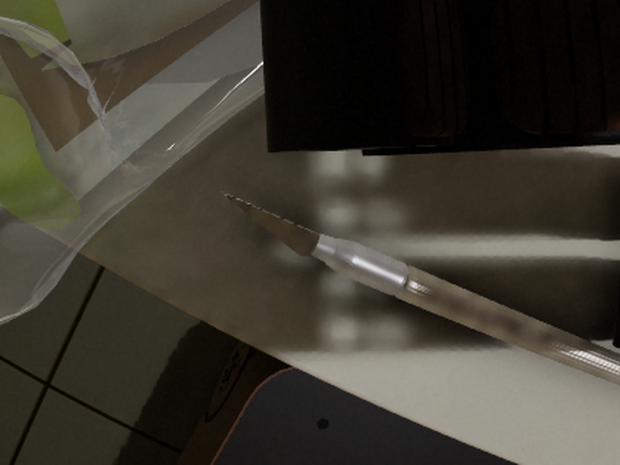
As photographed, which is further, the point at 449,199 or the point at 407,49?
the point at 449,199

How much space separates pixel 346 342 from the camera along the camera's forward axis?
0.450 ft

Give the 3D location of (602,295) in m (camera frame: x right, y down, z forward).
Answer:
(0.081, 0.019, 0.148)

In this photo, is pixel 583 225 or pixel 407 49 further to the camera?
pixel 583 225

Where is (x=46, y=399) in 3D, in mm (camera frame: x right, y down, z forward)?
(-405, 271, 826)

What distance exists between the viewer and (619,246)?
0.485 ft

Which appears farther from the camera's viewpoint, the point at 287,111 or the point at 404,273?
the point at 404,273

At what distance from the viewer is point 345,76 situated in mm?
43

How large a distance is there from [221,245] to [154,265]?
0.016m

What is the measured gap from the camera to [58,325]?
2.703 feet

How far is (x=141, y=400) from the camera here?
0.849 metres

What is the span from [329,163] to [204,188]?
0.029 metres

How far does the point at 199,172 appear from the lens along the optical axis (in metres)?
0.130

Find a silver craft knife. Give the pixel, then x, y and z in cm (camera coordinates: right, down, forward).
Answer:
(463,308), at (3.6, 1.8, 13.2)

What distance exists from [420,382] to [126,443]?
2.719ft

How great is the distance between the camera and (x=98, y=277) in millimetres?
830

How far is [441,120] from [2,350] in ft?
3.040

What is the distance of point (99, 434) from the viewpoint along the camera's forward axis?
2.761ft
